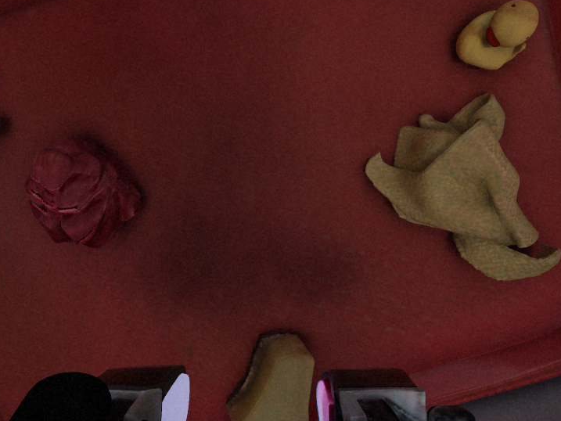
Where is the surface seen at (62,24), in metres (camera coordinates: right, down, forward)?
(-0.114, -0.097, 0.193)

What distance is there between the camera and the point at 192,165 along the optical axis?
0.20 metres

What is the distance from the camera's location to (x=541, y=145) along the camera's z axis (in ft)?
0.66

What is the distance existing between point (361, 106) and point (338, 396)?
146 millimetres

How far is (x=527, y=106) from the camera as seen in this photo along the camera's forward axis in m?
0.20

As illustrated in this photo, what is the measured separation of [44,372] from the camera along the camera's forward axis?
0.23m

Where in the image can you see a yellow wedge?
[265,412]

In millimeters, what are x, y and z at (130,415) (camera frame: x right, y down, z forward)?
(-37, 51, 91)

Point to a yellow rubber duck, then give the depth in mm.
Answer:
(485, 51), 178 mm

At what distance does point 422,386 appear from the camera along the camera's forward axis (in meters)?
0.22

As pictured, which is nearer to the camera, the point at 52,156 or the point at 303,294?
the point at 52,156

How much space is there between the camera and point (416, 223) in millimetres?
202

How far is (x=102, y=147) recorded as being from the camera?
204 mm

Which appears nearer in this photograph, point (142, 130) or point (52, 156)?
point (52, 156)

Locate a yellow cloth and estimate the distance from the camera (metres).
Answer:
(457, 156), 0.168 metres

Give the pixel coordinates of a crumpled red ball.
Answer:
[94,181]

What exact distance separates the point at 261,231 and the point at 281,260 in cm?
2.1

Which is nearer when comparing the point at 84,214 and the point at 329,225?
the point at 84,214

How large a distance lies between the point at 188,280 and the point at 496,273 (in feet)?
0.56

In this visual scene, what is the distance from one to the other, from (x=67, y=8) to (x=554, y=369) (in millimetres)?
333

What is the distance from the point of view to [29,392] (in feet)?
0.23
